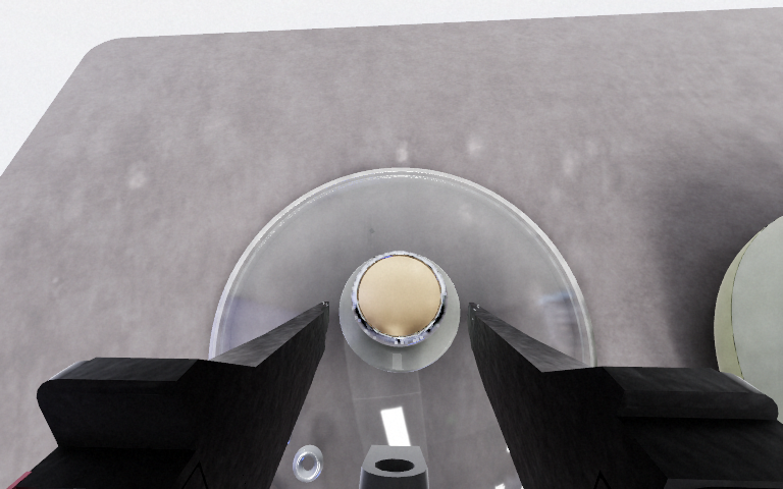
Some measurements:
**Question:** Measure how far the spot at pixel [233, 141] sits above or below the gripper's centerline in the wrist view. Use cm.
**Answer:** 8.2 centimetres up

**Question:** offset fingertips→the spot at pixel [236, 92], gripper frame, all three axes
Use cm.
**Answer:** 16.7 centimetres to the left, 13.0 centimetres up, 20.4 centimetres forward

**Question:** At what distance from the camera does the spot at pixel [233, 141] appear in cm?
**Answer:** 26.4 centimetres

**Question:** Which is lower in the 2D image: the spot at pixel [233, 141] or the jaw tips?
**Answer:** the jaw tips

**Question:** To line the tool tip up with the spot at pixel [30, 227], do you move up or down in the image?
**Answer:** up

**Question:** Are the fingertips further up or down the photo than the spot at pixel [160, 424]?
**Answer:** up

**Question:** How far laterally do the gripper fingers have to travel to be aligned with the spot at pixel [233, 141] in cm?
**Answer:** 15.2 centimetres to the left

